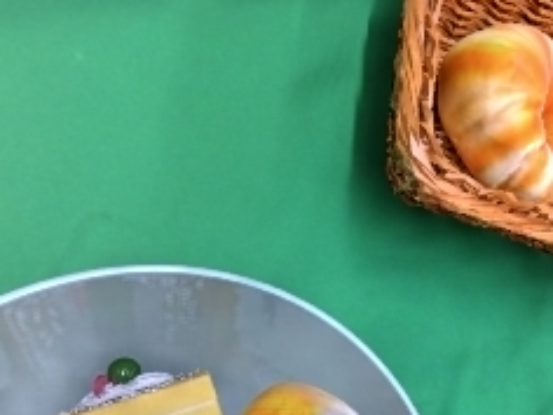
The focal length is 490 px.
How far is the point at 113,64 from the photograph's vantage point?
0.952 ft

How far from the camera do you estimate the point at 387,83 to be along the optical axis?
0.335 m

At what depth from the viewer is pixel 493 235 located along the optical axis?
0.319 m

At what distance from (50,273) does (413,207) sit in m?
0.206

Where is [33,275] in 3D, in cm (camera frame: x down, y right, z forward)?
(3.6, -11.1, 24.3)

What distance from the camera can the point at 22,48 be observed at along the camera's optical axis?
0.919 feet

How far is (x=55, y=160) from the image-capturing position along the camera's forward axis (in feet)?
0.868

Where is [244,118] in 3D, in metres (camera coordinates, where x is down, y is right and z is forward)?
(-0.044, -0.015, 0.300)

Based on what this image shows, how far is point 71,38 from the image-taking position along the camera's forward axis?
28.9 centimetres

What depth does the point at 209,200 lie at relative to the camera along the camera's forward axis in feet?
0.910

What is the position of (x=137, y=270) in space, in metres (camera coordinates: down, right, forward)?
(0.022, -0.042, 0.157)

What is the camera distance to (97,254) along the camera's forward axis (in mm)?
250

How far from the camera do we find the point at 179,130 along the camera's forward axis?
0.942ft

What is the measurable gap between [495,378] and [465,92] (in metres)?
0.173
